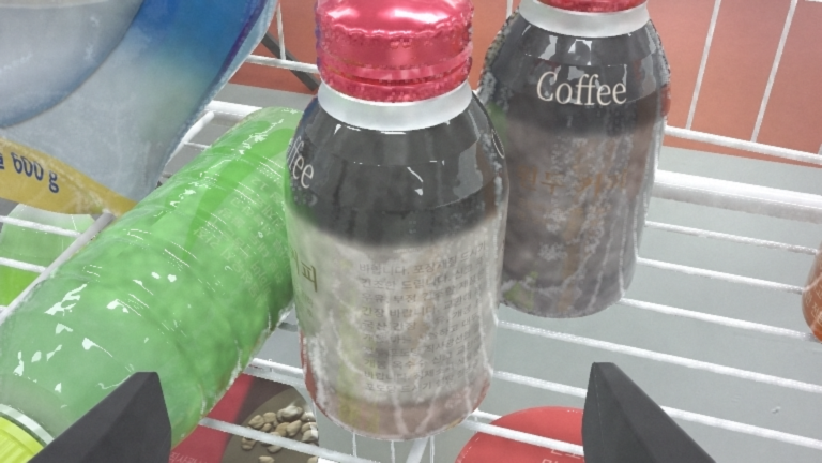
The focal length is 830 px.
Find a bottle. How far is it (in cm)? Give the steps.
Position in the image: (384, 342)
Opposite edges: (286, 220), (506, 220)
Size in the image = 506 - 286 = 220 px
True size ~ 5.7 cm
Distance = focal length * true size / size in the image = 830 * 5.7 / 220 = 21.5 cm
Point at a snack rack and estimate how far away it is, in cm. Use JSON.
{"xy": [695, 192], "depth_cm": 35.9}
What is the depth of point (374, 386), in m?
0.233
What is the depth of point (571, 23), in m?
0.238
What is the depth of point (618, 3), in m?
0.233
